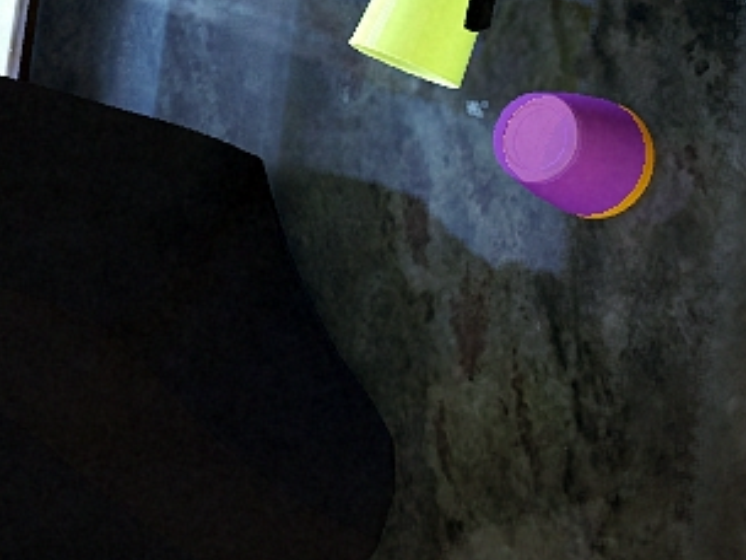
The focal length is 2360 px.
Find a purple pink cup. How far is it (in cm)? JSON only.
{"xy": [543, 133], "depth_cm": 143.3}
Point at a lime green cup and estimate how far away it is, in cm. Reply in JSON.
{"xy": [396, 15], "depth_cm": 147.8}
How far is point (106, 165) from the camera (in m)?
1.519
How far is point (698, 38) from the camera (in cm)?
148.6
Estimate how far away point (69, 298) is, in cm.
154.6
